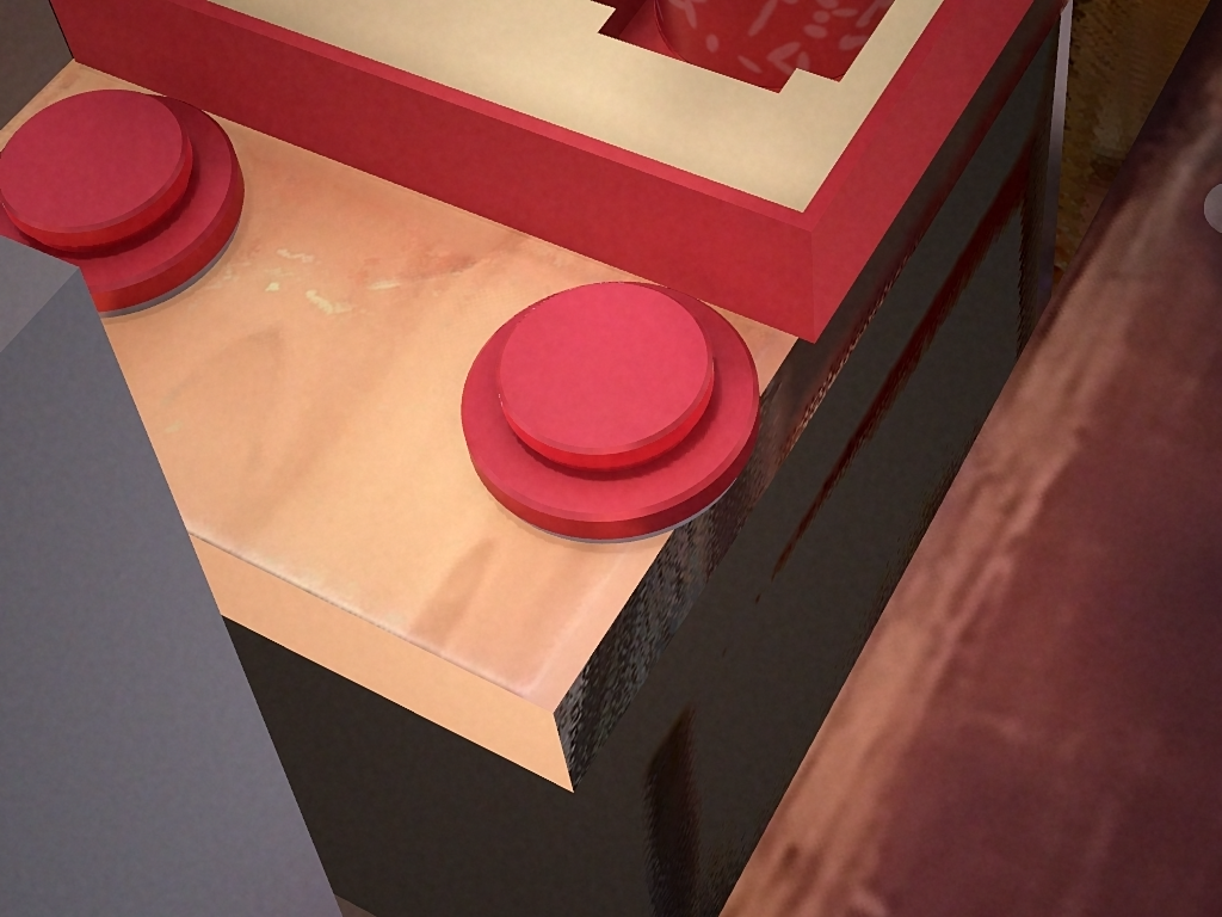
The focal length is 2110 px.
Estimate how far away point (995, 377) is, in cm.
104.1
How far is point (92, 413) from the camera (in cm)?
25.3
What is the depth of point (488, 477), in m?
0.660
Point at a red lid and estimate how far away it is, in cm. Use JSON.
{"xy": [621, 404], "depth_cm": 64.9}
